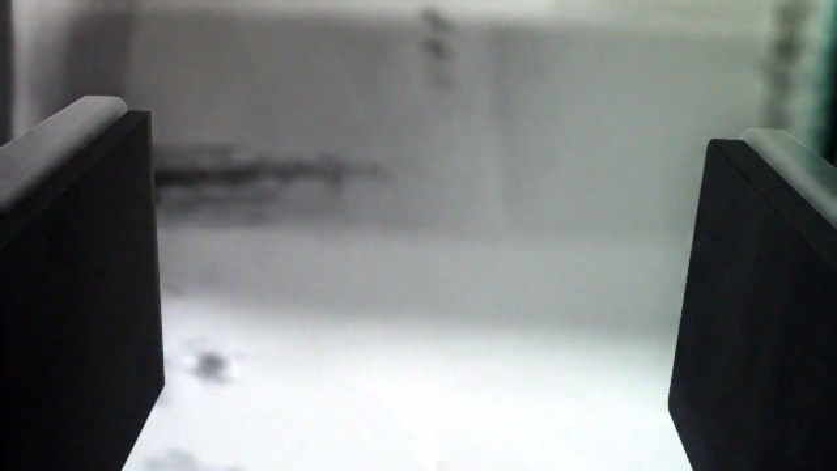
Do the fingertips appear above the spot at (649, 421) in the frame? yes
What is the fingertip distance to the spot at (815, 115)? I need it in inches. 2.3
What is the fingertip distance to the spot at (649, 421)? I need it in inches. 2.7
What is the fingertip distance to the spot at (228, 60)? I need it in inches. 1.8
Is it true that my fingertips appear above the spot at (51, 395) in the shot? yes
